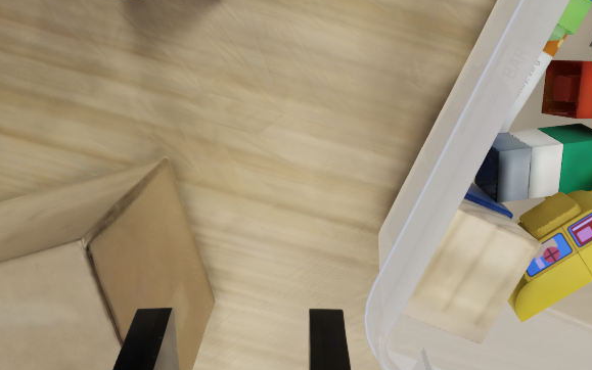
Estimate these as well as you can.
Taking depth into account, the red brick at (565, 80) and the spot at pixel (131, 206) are 25.3 centimeters apart.
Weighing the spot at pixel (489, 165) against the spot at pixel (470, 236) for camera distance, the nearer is the spot at pixel (470, 236).
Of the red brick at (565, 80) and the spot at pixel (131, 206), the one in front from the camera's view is the spot at pixel (131, 206).
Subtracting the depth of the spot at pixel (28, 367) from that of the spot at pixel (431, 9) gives 11.5 centimeters.
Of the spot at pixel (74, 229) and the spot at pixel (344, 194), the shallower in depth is the spot at pixel (74, 229).
